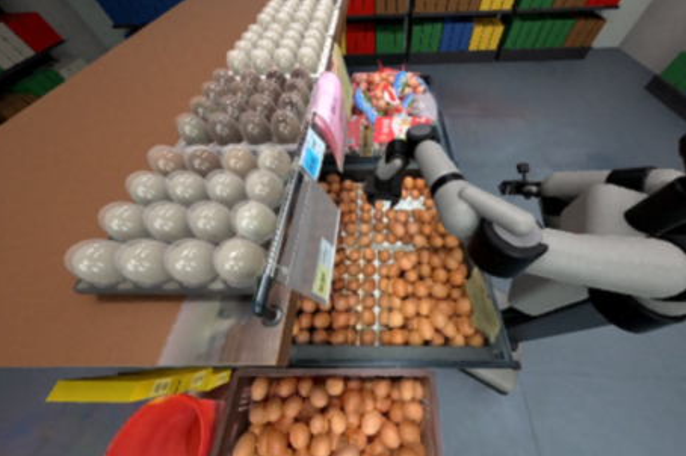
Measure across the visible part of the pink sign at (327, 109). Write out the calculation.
Real span ≈ 15.6 cm
Edges: (323, 72), (333, 153)
Apparent span = sqrt((333 - 323)^2 + (153 - 72)^2) = 82 px
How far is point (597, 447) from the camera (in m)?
1.046
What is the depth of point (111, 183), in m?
0.334
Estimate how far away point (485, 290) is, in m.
0.588
